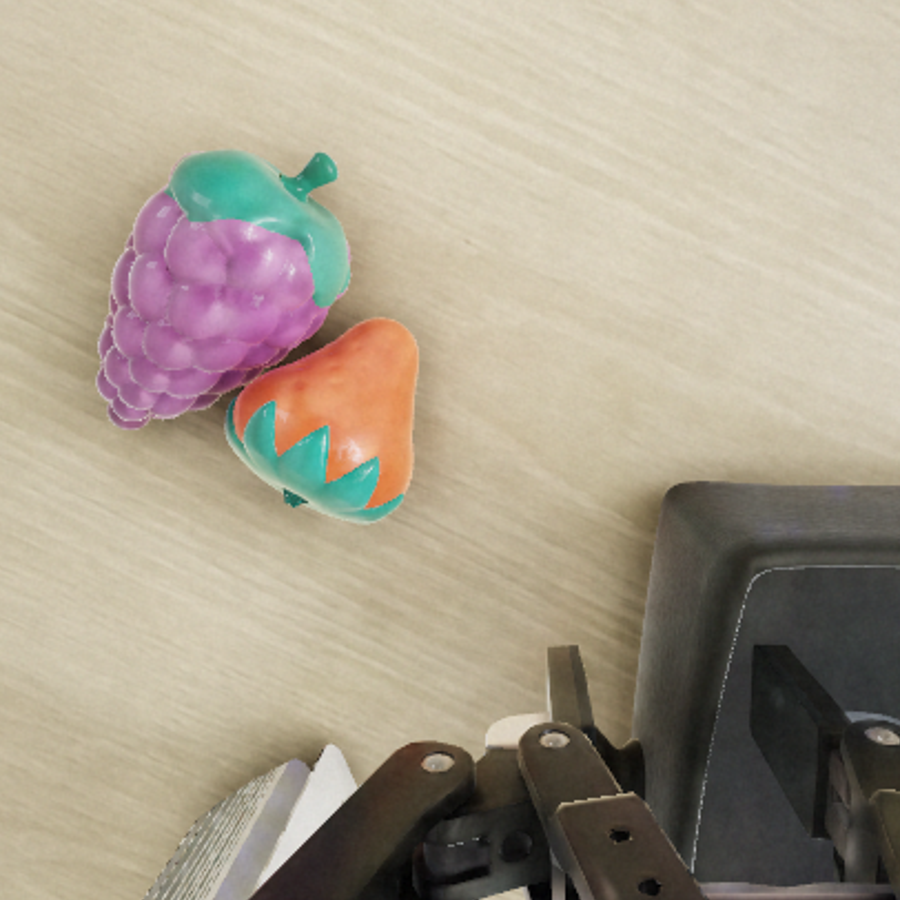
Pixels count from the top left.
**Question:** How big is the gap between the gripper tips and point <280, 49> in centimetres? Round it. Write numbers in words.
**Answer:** Eighteen centimetres

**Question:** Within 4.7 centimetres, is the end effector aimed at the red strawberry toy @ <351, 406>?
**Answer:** No

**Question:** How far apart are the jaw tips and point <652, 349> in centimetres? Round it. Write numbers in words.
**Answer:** Nine centimetres

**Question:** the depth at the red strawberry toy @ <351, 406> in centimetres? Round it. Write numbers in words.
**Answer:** Sixteen centimetres

